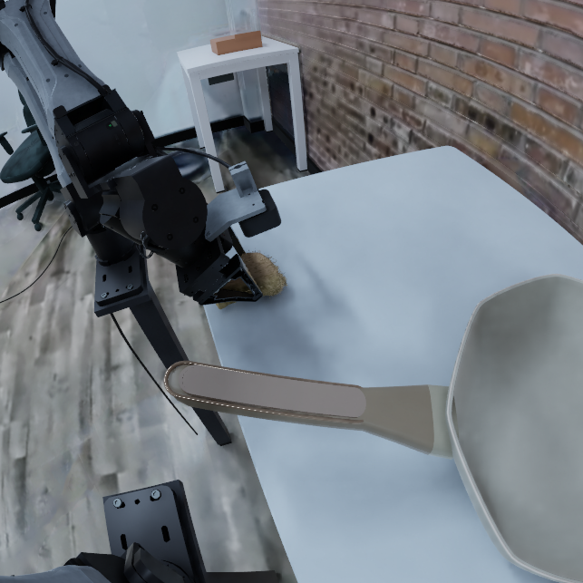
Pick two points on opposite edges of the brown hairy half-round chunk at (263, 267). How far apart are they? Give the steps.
Physical span ≈ 5.8 cm
Opposite edges: (254, 252), (278, 292)
Span in the image = √((278 - 254)² + (292 - 252)²) = 47 px
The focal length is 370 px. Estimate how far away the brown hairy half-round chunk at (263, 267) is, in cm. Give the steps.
Depth = focal length × physical span / span in the image = 370 × 5.8 / 47 = 45.7 cm
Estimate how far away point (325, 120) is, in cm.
167.3
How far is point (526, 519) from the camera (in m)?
0.23
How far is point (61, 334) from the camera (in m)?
1.48
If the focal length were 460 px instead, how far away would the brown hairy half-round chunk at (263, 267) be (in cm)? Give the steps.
Depth = focal length × physical span / span in the image = 460 × 5.8 / 47 = 56.8 cm
